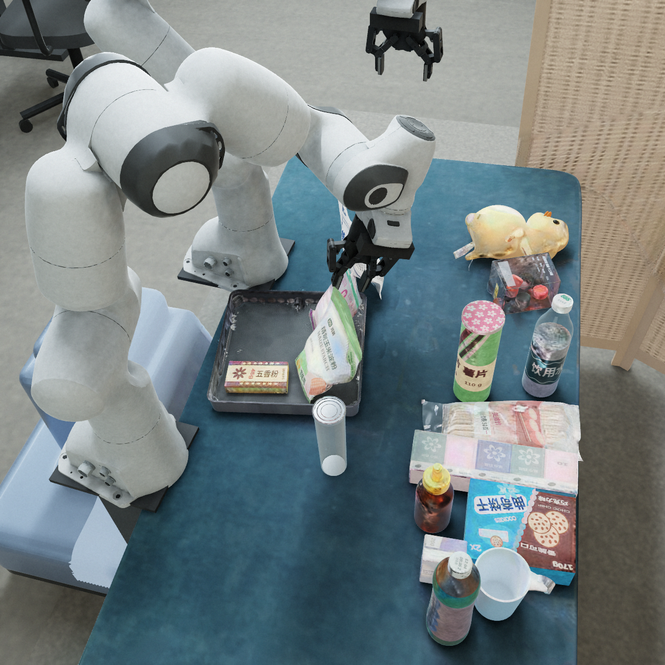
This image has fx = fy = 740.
Range to the yellow plush toy at [506, 237]? Answer in cm. Round it. Say it as you would aloud.
One hundred forty-five centimetres

quick check: point [444, 377] or the drink bottle at [448, 589] closer to cam?
The drink bottle at [448, 589]

Give me the depth of point [43, 425]. Answer in cm. Round it. Say it as you would aloud.
One hundred eighty-seven centimetres

Please report the distance between the lens and point [386, 151]. Answer in cm. Round it. Say it as you would aloud.
One hundred nine centimetres

What's the camera's distance to point [313, 340]? Answer in cm. Round it. Say it as you would aloud.
One hundred thirty-four centimetres

Give me the depth of point [414, 461]. Answer in cm. Round it. Say it as you would aloud.
One hundred twenty centimetres

dist the yellow plush toy at [506, 237] to the drink bottle at [448, 589]? Answer in cm. Round it. Say it as you would aloud.
Seventy-five centimetres

